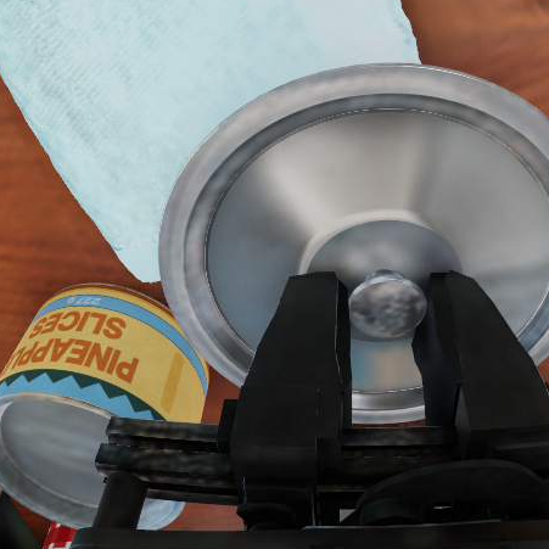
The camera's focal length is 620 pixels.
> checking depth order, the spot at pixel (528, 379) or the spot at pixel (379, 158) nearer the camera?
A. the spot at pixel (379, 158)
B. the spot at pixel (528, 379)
B.
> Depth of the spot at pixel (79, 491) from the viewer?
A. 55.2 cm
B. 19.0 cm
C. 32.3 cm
B.
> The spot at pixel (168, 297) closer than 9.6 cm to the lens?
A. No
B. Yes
A.
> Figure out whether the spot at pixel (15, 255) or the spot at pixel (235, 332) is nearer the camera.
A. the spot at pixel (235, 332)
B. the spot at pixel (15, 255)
A.
